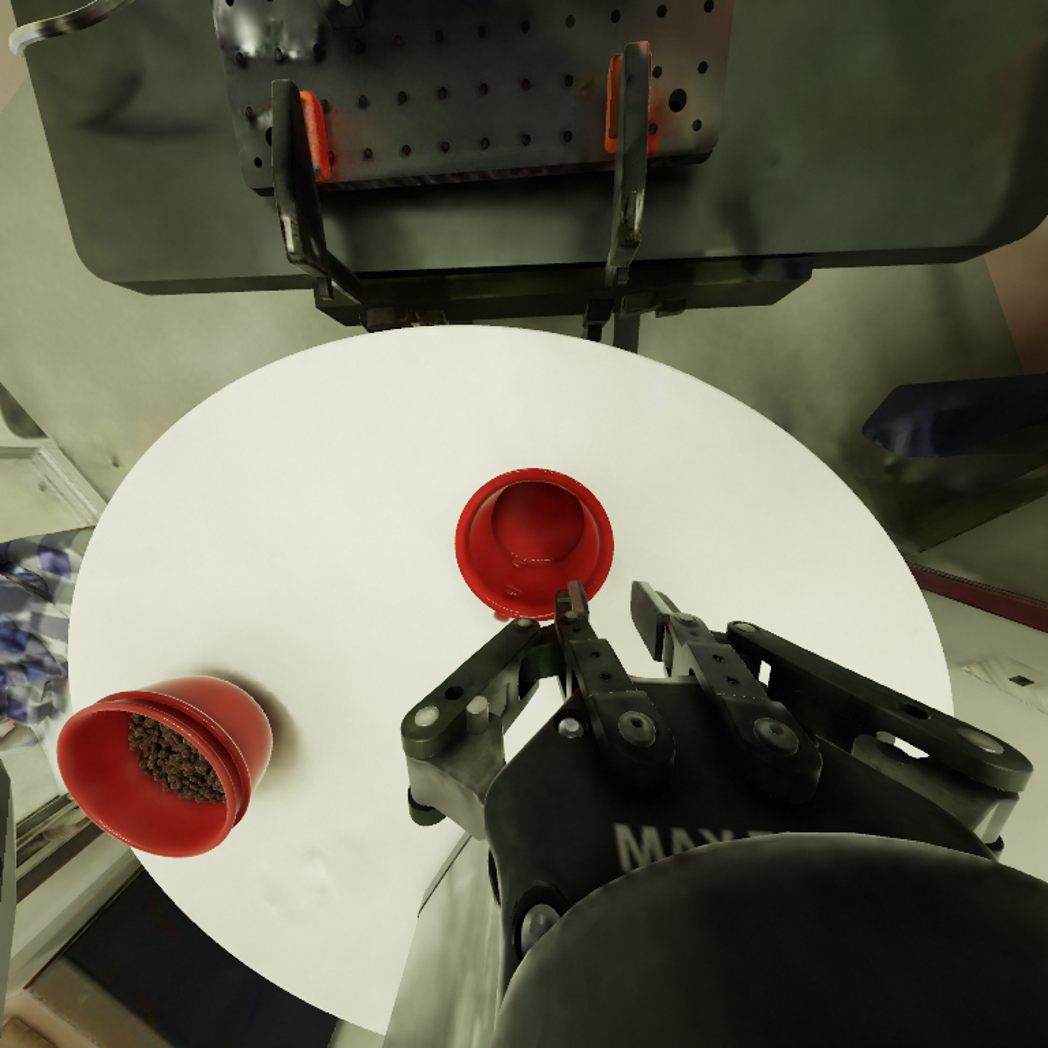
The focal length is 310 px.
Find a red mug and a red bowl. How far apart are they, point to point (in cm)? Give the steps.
Red mug: pixel (542, 512), depth ≈ 25.3 cm
Red bowl: pixel (120, 798), depth ≈ 29.2 cm
Difference in the image plane ≈ 48.2 cm
Depth difference = 29.2 - 25.3 = 3.9 cm
Distance = sqrt(difference in the image plane^2 + depth difference^2) = sqrt(48.2^2 + 3.9^2) = 48.4 cm
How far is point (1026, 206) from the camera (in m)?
0.211
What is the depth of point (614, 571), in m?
0.263
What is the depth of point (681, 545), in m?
0.253
